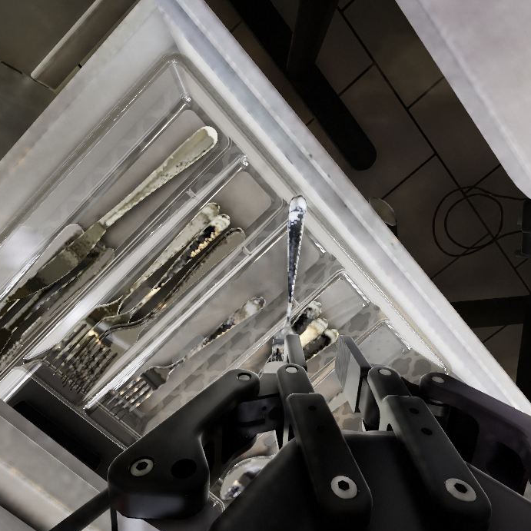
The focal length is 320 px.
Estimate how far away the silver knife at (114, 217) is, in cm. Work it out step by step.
Actual size ≈ 21.8 cm
Edge pixels: (22, 298), (215, 130)
Apparent size = sqrt((215 - 22)^2 + (298 - 130)^2) = 256 px
Depth = focal length * actual size / apparent size = 320 * 21.8 / 256 = 27.2 cm
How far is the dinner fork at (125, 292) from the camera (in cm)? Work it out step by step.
Actual size ≈ 19.8 cm
Edge pixels: (53, 359), (219, 206)
Apparent size = sqrt((219 - 53)^2 + (359 - 206)^2) = 226 px
Depth = focal length * actual size / apparent size = 320 * 19.8 / 226 = 28.0 cm
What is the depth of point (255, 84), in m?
0.177
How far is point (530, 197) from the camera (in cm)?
26.9
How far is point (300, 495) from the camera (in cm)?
7.3
